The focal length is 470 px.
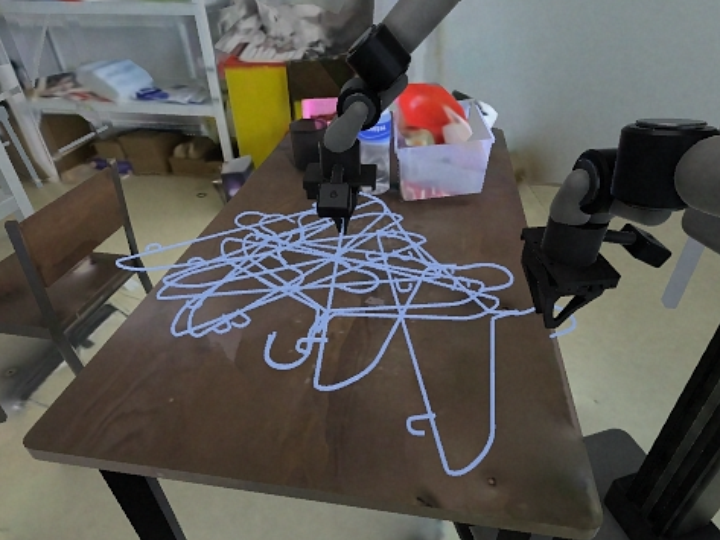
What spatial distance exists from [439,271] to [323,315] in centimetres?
20.2

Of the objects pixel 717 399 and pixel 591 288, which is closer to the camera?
pixel 591 288

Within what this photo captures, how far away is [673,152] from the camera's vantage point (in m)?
0.32

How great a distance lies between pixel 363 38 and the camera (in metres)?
0.54

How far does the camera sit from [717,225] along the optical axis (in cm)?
51.6

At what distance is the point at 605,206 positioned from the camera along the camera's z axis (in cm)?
39.5

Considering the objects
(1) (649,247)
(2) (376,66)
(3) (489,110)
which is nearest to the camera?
(1) (649,247)

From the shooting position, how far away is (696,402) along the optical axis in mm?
739

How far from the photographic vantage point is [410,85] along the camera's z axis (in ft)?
3.70

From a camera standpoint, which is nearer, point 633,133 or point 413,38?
point 633,133

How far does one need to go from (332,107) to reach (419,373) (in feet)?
3.18

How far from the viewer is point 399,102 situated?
1.04 metres

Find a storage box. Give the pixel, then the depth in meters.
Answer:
(434,131), 0.972 meters

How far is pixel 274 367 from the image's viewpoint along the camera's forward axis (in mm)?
578

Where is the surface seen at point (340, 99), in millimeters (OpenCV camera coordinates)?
(-24, -215, 582)

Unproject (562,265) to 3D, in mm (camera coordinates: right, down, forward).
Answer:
(208, -5, 475)

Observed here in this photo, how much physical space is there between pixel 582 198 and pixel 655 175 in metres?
0.08

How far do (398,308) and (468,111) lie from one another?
0.70 meters
